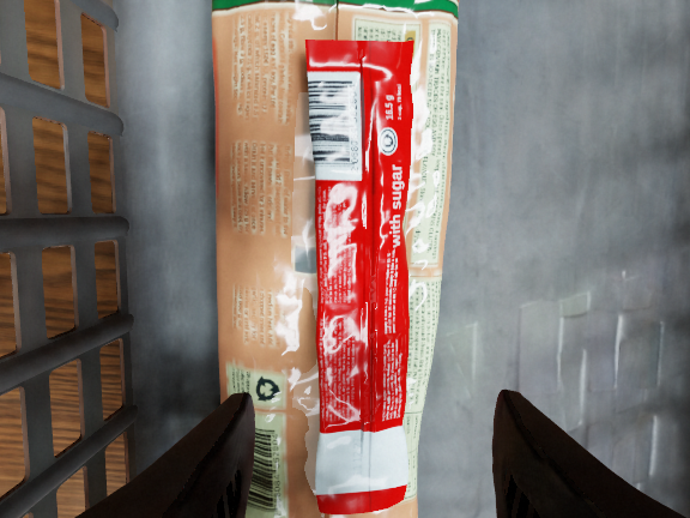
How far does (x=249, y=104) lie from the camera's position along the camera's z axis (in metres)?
0.14

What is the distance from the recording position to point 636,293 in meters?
0.18

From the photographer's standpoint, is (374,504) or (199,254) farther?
(199,254)

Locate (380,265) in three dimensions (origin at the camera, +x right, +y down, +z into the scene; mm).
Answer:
(11, 2, 138)

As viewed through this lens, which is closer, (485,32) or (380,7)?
(380,7)

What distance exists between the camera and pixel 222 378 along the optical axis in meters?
0.16

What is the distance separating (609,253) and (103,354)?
0.761 feet

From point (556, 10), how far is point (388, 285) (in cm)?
12.8

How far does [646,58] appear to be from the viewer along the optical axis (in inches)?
6.75

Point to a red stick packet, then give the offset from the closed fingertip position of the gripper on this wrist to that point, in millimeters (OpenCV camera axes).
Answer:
[368,198], offset (2, -53, 41)

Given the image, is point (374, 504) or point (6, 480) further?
point (6, 480)

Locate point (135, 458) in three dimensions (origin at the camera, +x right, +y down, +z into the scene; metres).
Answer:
(-0.082, 0.078, 0.177)

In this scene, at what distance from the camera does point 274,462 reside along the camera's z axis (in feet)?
0.50

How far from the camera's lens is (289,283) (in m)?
0.15

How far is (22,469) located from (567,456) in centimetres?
25.9

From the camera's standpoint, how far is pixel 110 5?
6.16 inches

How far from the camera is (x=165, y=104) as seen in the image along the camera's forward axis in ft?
0.58

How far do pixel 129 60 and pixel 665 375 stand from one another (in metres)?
0.25
